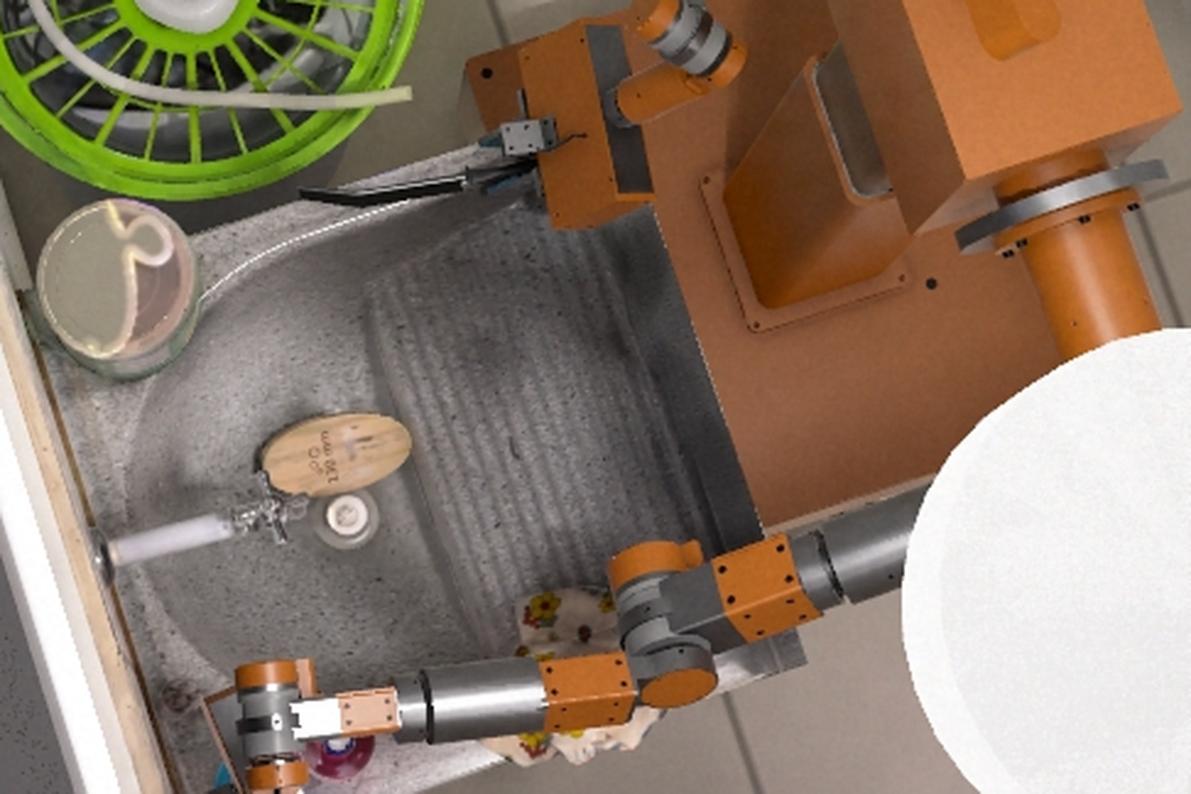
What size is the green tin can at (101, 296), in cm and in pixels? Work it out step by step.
Actual size ≈ 13.3 cm
Opposite edges: (60, 338), (175, 223)
Size in pixels = √((175 − 60)² + (338 − 223)²) = 163 px
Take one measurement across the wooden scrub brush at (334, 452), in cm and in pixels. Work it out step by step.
Actual size ≈ 7.2 cm
Opposite edges: (325, 414), (345, 492)
Size in pixels = √((345 − 325)² + (492 − 414)²) = 81 px
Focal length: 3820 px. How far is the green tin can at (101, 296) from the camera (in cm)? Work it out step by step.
Distance = focal length × actual size ÷ size in pixels = 3820 × 13.3 ÷ 163 = 311.7 cm
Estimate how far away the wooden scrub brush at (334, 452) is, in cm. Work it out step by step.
Distance = focal length × actual size ÷ size in pixels = 3820 × 7.2 ÷ 81 = 339.6 cm
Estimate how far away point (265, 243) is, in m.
3.283
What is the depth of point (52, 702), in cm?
158.1
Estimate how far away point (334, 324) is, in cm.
340.8
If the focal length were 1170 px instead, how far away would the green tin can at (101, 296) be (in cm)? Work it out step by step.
Distance = focal length × actual size ÷ size in pixels = 1170 × 13.3 ÷ 163 = 95.5 cm
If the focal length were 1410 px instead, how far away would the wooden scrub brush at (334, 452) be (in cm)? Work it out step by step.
Distance = focal length × actual size ÷ size in pixels = 1410 × 7.2 ÷ 81 = 125.3 cm
